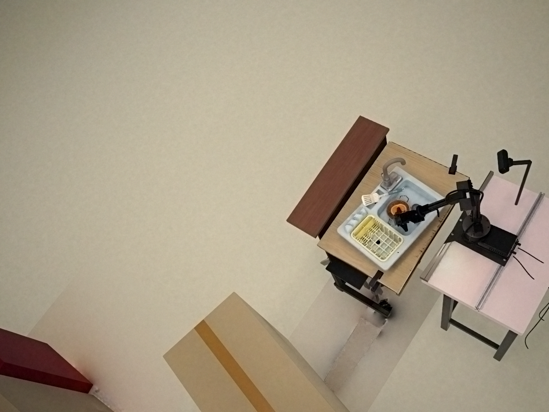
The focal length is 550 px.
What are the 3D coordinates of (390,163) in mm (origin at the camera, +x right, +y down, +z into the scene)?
(454, -167, 2134)

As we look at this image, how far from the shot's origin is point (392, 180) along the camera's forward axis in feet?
7.515

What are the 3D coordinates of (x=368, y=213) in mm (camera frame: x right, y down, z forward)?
(389, 29, 2264)

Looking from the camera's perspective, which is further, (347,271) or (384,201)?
(347,271)

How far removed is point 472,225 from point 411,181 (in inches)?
12.18

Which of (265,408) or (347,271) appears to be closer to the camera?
(265,408)

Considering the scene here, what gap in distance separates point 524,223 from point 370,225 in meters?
0.610

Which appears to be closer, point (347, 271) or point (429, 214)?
point (429, 214)

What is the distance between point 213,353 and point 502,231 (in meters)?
1.204

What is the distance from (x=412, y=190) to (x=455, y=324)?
0.751m

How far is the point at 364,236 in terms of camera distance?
89.10 inches

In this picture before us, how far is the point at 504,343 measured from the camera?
7.701 feet

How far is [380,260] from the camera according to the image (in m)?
2.164

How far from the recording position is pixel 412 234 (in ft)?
7.145

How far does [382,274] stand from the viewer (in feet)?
7.272

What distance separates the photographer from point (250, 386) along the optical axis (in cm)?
192.3

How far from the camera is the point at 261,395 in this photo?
1901 mm
